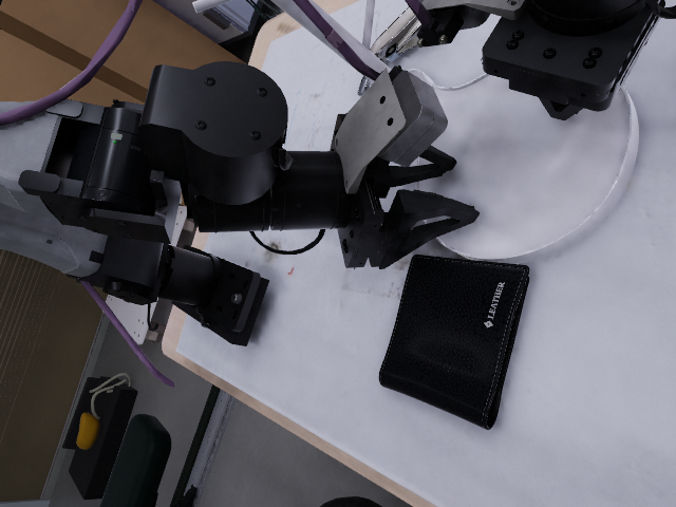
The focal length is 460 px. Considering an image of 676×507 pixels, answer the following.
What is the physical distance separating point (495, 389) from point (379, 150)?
0.175 m

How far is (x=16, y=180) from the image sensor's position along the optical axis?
0.868ft

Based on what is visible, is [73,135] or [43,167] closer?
[43,167]

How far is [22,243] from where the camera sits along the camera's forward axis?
0.400 metres

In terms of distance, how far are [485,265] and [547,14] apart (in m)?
0.171

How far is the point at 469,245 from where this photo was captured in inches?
13.89

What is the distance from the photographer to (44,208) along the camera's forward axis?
28.7cm

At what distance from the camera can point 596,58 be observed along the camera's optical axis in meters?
0.216

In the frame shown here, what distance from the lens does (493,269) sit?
1.091 feet

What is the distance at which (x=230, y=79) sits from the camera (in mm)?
236

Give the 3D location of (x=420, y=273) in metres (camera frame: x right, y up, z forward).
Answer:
(0.068, -0.016, 0.373)

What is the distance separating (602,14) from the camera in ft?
0.688

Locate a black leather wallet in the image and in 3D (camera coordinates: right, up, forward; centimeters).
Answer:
(432, 342), at (7.2, -6.8, 34.8)

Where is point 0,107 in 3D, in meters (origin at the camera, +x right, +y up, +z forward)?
(-0.203, 0.088, 0.275)

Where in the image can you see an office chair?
[151,447]

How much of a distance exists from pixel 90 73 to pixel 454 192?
274mm

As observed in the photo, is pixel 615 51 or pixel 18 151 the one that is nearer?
pixel 615 51

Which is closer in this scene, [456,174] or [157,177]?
[157,177]

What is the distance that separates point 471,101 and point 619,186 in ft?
0.484
